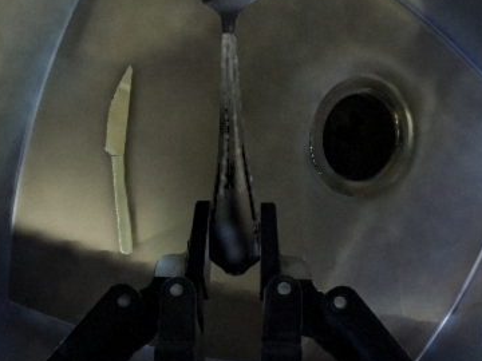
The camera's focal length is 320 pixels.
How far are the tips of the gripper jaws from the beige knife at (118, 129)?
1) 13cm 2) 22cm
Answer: 1)
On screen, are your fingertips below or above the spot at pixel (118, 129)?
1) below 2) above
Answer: 1)
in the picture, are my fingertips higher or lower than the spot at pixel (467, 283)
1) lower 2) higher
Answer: 2)
